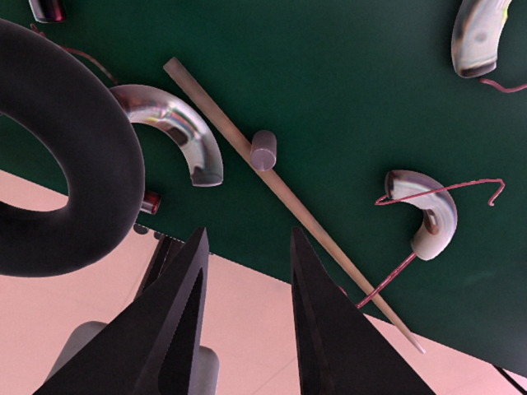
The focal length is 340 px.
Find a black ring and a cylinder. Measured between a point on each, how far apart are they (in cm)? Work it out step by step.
Black ring: pixel (101, 179), depth: about 8.2 cm
Cylinder: pixel (261, 146), depth: about 14.0 cm
Offset in the image plane: about 4.1 cm
Depth offset = 14.0 - 8.2 = 5.8 cm
Total distance = sqrt(offset in the image plane^2 + depth offset^2) = sqrt(4.1^2 + 5.8^2) = 7.1 cm
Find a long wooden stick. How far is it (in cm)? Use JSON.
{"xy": [223, 126], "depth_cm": 14.7}
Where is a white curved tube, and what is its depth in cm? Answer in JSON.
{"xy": [431, 230], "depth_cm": 16.8}
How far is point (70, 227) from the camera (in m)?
0.091
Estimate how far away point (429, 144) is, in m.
0.155
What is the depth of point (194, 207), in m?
0.181
